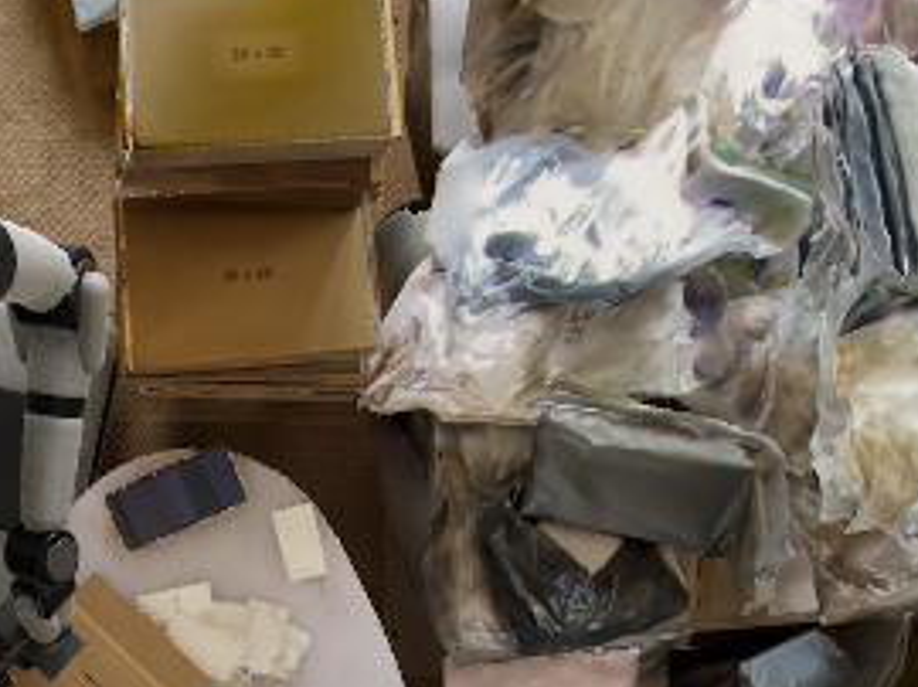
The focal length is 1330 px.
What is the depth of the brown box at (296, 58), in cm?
148.5
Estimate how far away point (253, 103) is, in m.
1.412
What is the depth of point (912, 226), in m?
1.564
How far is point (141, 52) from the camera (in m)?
1.397
